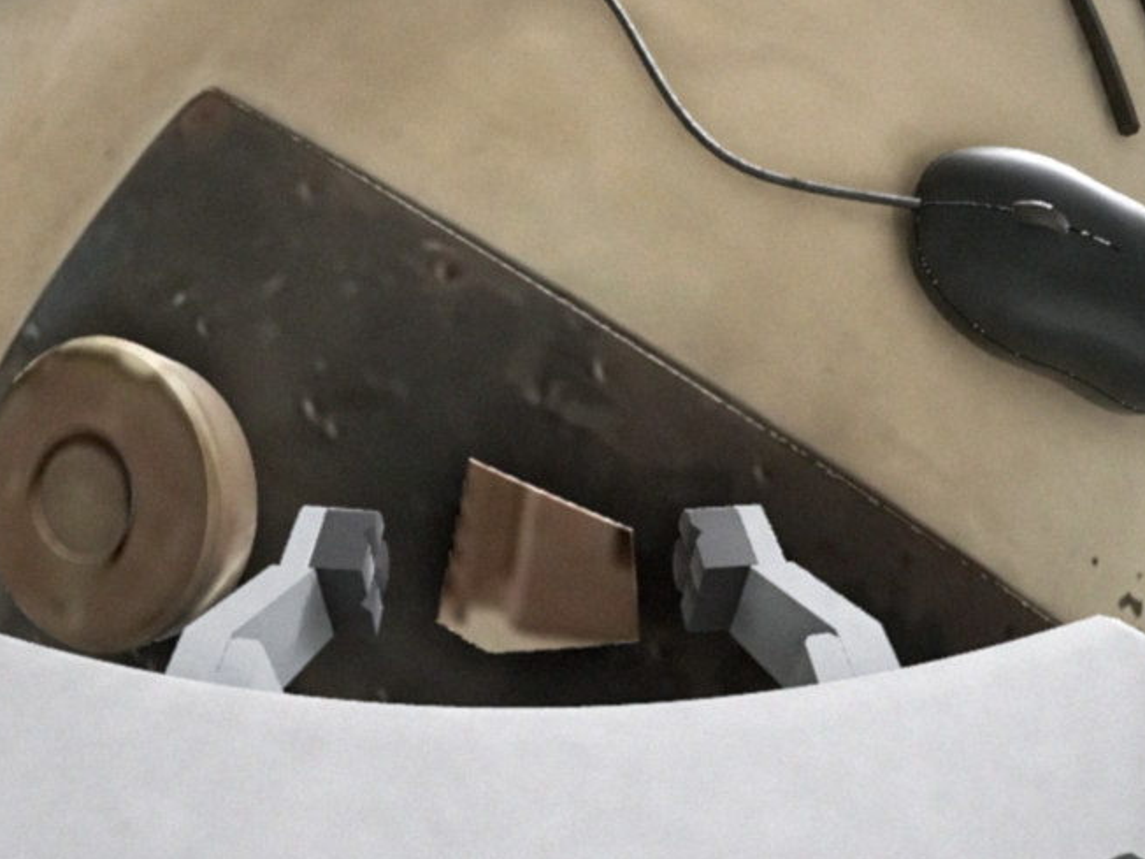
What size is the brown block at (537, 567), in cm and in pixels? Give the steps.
True size ≈ 3.5 cm
Endpoints: (451, 550), (635, 587)
Size in the image = √((635 - 451)² + (587 - 550)²) = 188 px
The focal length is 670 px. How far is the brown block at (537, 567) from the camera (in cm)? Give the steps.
Distance = focal length × true size / size in the image = 670 × 3.5 / 188 = 12.5 cm
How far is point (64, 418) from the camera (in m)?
0.12
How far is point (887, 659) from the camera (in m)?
0.08
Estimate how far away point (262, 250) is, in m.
0.15
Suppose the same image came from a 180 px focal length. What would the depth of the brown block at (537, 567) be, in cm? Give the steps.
Distance = focal length × true size / size in the image = 180 × 3.5 / 188 = 3.4 cm
